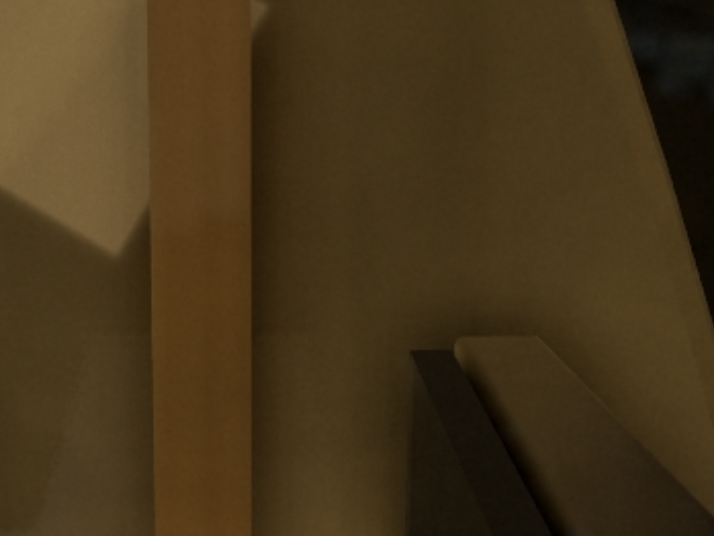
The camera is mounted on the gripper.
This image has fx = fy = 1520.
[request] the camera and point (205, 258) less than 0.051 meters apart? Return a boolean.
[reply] false
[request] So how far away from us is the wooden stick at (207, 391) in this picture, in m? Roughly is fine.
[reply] Roughly 0.09 meters.
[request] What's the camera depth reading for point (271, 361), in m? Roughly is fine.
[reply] It's 0.09 meters away.
